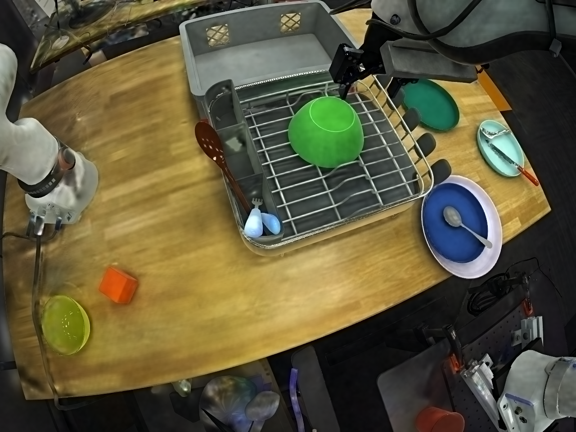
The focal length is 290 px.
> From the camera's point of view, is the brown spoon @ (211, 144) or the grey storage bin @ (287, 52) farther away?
The grey storage bin.
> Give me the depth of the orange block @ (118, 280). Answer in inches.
About 17.5in.
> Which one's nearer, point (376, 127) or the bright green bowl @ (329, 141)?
The bright green bowl @ (329, 141).
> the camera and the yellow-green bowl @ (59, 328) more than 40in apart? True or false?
False.
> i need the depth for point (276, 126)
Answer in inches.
About 22.8in.
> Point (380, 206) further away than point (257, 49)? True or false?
False.
